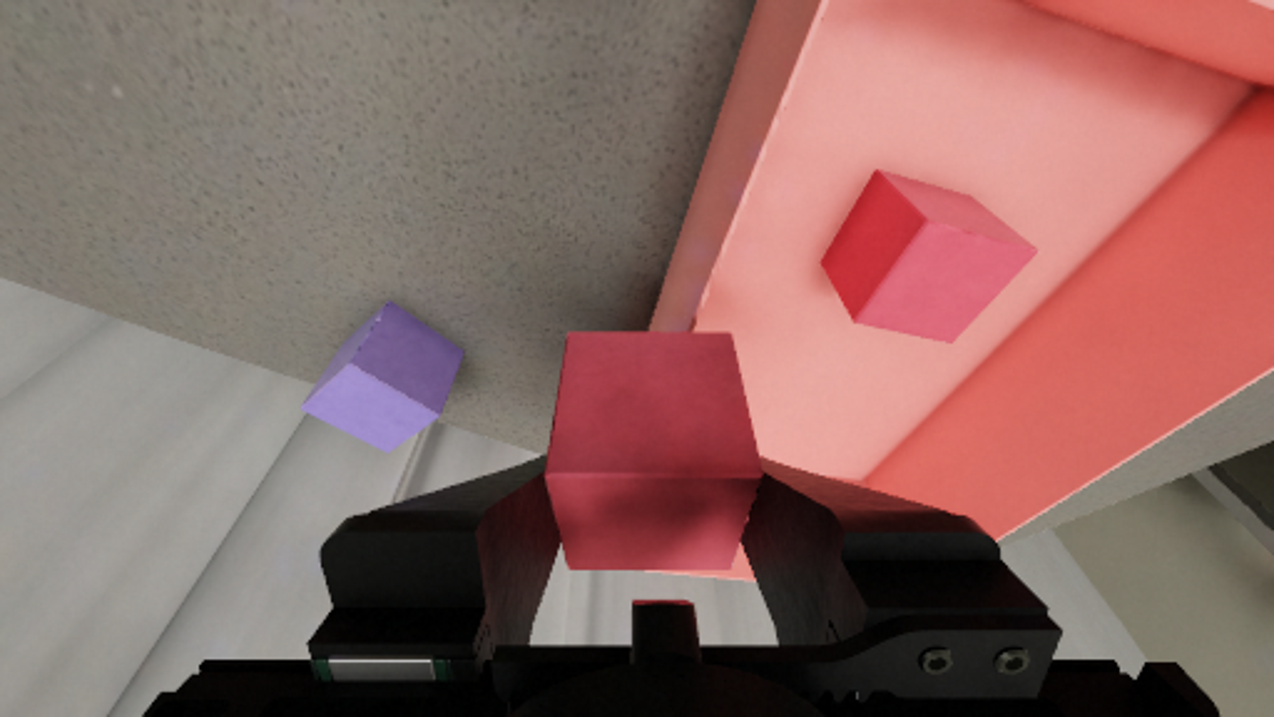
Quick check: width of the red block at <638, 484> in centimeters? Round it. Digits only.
5
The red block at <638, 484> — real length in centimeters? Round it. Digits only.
8
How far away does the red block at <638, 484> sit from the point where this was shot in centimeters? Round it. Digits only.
12
